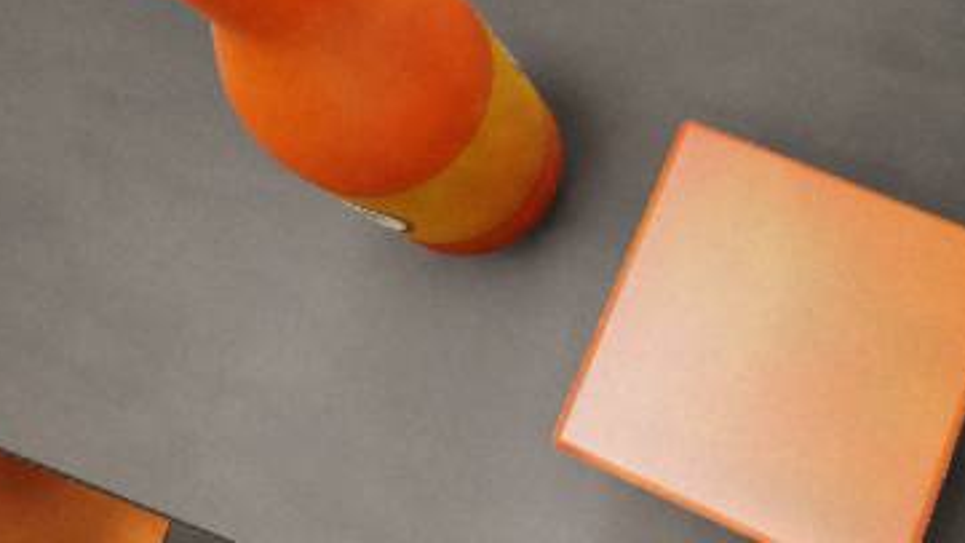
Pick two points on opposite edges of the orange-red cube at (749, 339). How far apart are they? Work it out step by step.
Actual size ~ 4.6 cm
Endpoints: (614, 287), (962, 423)
Apparent size = sqrt((962 - 614)**2 + (423 - 287)**2) = 374 px
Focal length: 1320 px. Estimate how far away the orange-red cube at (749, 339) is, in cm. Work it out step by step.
Distance from the camera = focal length * actual size / apparent size = 1320 * 4.6 / 374 = 16.2 cm
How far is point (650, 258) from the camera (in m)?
0.173
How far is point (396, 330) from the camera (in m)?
0.224
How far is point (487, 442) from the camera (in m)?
0.217
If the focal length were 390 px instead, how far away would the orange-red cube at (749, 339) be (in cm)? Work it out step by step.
Distance from the camera = focal length * actual size / apparent size = 390 * 4.6 / 374 = 4.8 cm
